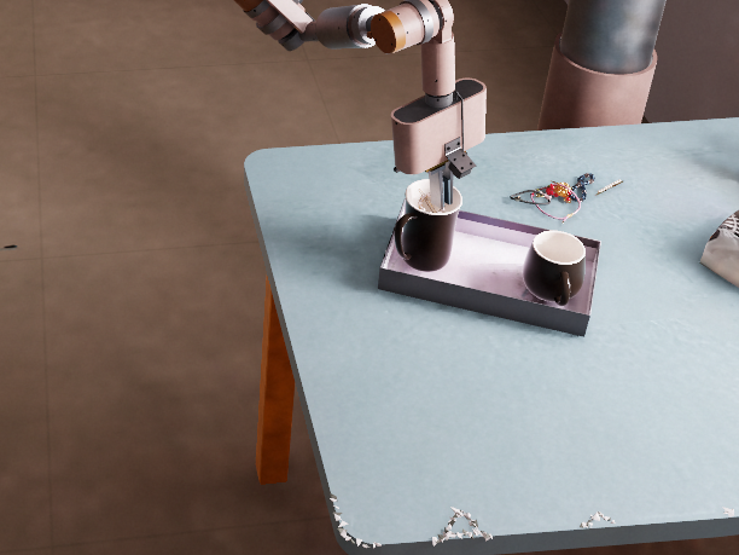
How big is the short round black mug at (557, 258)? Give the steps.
Actual size ≈ 10.0 cm
Opposite edges: (543, 299), (567, 233)
Size in pixels = √((567 − 543)² + (299 − 233)²) = 70 px
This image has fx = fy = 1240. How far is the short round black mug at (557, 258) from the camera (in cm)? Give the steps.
Depth = focal length × actual size / size in pixels = 1240 × 10.0 / 70 = 177.1 cm
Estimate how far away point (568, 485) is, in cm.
149.0
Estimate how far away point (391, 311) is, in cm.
173.2
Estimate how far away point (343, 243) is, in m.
1.851
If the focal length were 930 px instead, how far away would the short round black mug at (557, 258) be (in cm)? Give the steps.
Depth = focal length × actual size / size in pixels = 930 × 10.0 / 70 = 132.9 cm
